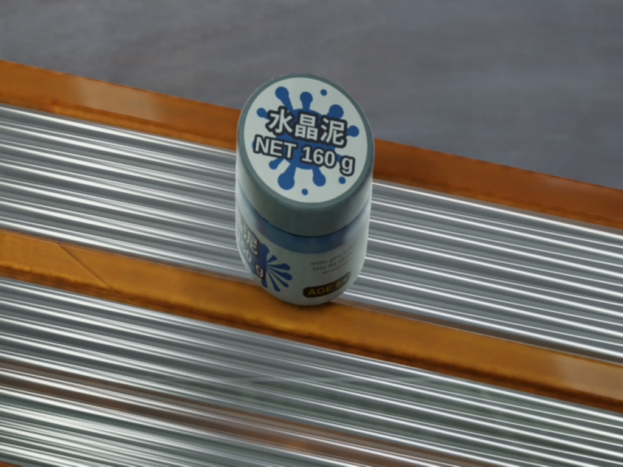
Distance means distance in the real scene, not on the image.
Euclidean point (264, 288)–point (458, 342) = 3.2 in
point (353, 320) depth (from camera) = 28.6 in
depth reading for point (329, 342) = 28.4 in
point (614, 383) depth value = 28.2 in
